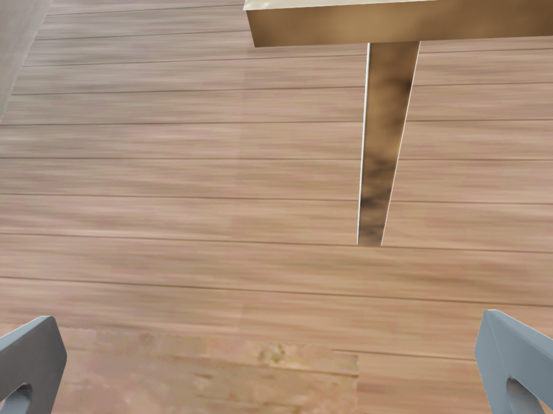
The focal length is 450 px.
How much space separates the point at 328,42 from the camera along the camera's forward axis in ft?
0.904

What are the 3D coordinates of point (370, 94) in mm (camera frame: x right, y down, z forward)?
(107, -127, 505)

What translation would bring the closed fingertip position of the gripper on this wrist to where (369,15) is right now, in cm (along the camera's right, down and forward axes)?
(5.5, -14.0, 14.9)

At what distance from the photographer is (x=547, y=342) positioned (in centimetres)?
8.4

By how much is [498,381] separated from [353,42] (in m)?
0.225

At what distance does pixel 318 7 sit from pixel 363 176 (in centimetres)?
43.4

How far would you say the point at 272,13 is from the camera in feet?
0.852

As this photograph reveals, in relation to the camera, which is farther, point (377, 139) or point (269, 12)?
point (377, 139)

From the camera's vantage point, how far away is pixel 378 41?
27.1 cm

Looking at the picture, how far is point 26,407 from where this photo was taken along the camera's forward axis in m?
0.093

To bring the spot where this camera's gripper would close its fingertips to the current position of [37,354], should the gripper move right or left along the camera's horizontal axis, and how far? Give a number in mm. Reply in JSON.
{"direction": "left", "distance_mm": 50}

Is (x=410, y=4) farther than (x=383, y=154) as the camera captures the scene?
No

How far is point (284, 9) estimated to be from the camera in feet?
0.841

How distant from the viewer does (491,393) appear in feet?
0.328

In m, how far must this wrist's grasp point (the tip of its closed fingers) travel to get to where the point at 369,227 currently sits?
0.747

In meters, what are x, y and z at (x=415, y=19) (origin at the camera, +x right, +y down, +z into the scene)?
(0.079, -0.107, 0.254)

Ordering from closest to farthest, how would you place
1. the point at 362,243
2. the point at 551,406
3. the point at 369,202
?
the point at 551,406 → the point at 369,202 → the point at 362,243

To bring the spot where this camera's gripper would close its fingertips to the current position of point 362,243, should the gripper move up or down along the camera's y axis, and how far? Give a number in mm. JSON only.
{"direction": "down", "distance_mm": 44}

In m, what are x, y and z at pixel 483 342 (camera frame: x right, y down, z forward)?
(0.048, 0.031, 0.104)

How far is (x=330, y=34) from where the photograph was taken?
0.270 metres

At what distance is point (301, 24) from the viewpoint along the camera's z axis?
10.43 inches

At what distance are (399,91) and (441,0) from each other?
258 mm

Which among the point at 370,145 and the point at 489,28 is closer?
the point at 489,28

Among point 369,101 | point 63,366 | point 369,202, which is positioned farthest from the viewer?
point 369,202

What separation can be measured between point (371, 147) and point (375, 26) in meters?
0.345

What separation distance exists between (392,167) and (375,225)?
0.208 m
